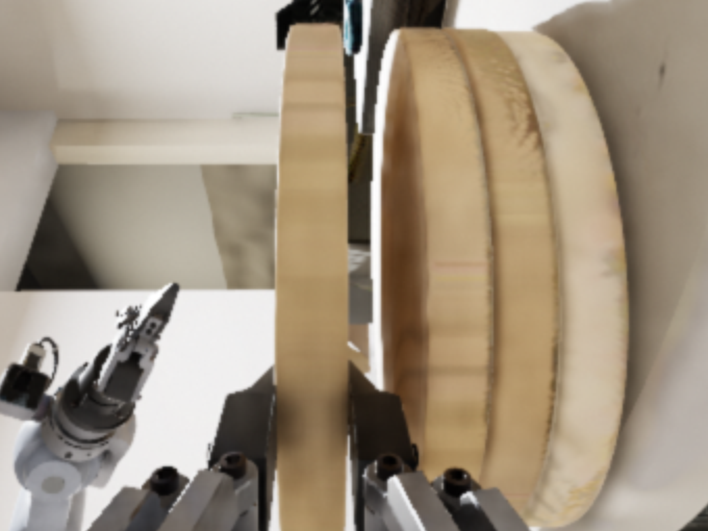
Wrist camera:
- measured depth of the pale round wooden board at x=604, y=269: 191mm.
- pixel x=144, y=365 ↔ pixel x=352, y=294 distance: 225mm.
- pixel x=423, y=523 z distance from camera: 112mm.
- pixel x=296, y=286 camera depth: 167mm.
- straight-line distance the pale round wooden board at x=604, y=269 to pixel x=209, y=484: 127mm.
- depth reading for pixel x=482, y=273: 190mm.
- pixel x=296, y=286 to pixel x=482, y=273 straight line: 57mm.
